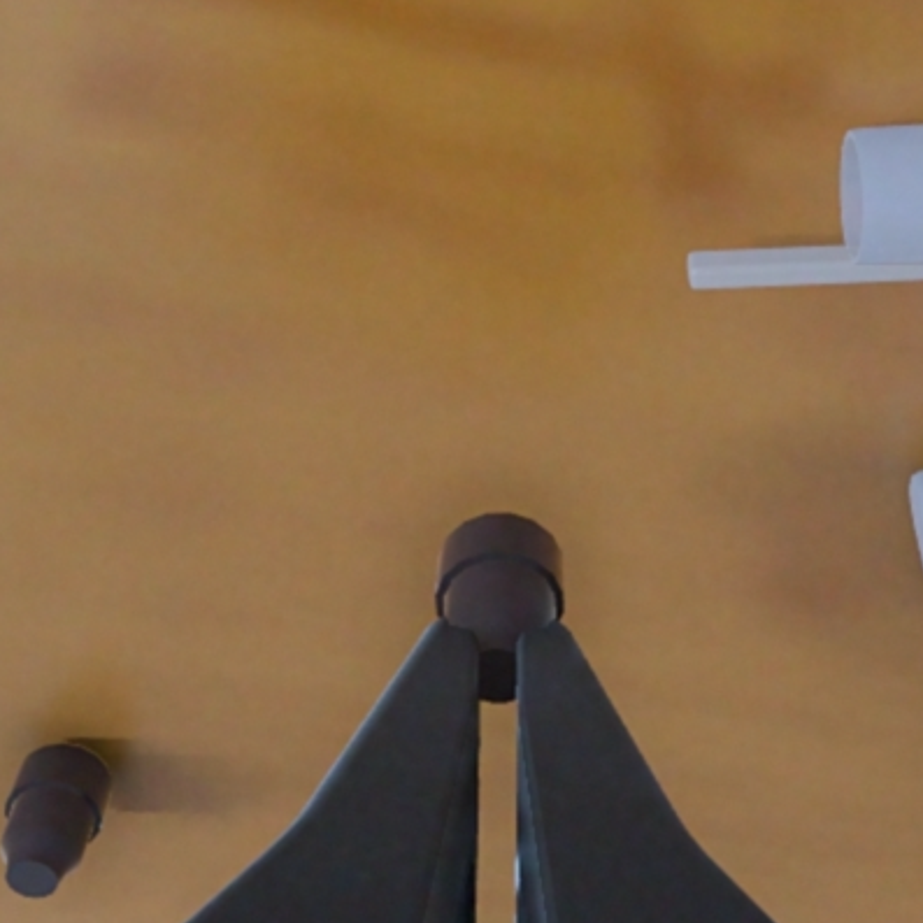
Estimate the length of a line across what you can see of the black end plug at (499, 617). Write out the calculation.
True size ~ 1.4 cm
Edges: (499, 512), (499, 703)
Size in the image = 703 - 512 = 191 px
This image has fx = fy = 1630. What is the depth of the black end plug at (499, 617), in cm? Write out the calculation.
Distance = focal length * true size / size in the image = 1630 * 1.4 / 191 = 11.9 cm
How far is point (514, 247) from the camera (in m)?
0.130
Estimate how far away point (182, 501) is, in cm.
14.3
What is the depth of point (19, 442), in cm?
14.0
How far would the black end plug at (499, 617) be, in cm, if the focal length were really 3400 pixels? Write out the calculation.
Distance = focal length * true size / size in the image = 3400 * 1.4 / 191 = 24.9 cm
